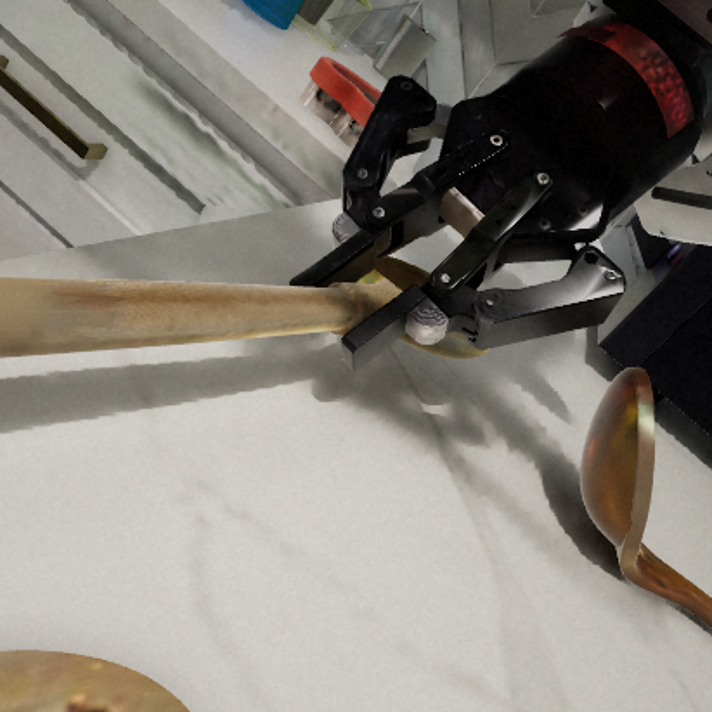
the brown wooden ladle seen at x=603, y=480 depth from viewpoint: 331 mm
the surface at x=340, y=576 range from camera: 230 mm
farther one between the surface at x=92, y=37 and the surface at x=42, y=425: the surface at x=92, y=37
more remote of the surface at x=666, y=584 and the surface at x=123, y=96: the surface at x=123, y=96
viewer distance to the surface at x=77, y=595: 170 mm
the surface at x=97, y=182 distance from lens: 729 mm
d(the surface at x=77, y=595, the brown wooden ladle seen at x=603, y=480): 235 mm
